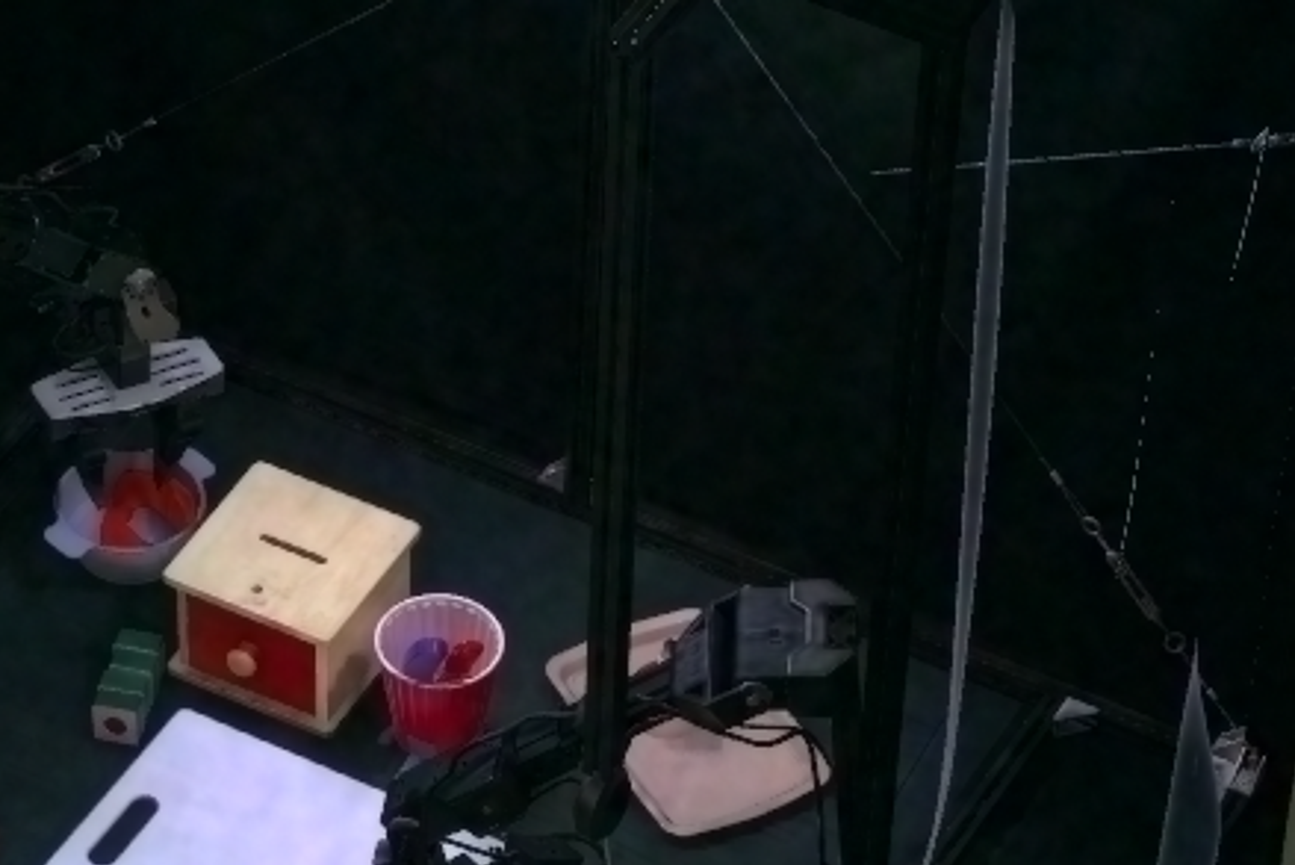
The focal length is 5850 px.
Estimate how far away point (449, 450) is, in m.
4.786
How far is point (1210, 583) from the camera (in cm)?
449.8
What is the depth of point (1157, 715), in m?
4.632
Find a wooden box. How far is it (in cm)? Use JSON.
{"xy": [287, 574], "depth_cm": 455.0}
